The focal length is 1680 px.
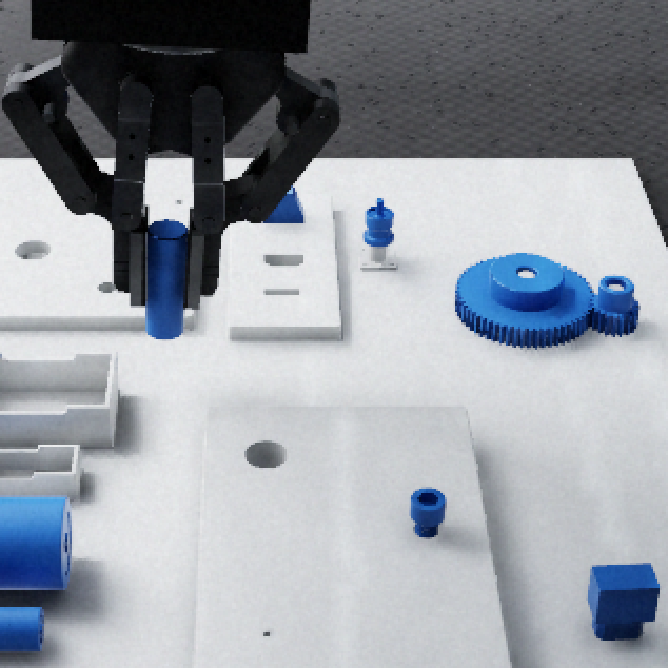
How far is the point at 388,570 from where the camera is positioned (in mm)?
608

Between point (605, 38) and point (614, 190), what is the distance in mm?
198

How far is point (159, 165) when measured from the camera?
34.41 inches

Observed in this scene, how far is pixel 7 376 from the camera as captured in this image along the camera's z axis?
2.312 feet

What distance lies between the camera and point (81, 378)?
707mm

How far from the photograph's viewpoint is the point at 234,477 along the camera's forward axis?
0.65 meters

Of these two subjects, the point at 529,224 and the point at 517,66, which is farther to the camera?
the point at 517,66

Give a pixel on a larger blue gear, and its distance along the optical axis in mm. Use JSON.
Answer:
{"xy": [534, 315], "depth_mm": 749}

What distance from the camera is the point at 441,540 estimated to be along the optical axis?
0.62 meters

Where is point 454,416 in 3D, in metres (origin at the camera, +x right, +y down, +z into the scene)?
(0.048, 0.033, 0.682)

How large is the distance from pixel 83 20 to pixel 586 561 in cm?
27.3

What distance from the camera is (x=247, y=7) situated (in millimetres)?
535

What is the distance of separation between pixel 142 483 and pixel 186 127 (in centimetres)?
14.2

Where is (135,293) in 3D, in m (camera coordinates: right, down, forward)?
(-0.080, -0.016, 0.676)

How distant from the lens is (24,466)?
667 millimetres

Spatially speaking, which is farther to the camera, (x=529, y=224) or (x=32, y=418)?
(x=529, y=224)

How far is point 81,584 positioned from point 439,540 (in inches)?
5.17
